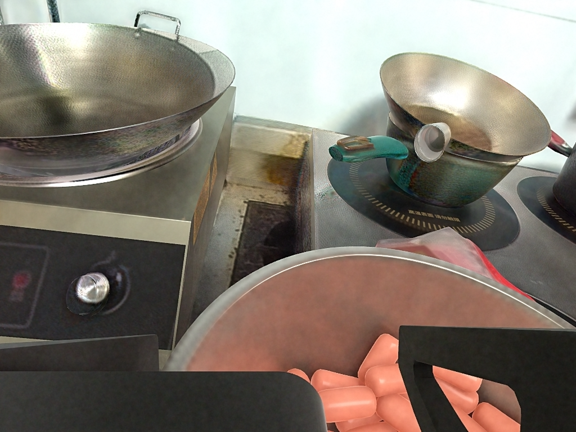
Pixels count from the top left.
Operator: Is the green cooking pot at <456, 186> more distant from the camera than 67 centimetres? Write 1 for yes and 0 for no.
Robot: 0
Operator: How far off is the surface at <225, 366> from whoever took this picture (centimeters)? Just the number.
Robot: 20.1
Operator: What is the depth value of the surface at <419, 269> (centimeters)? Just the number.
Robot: 25.2
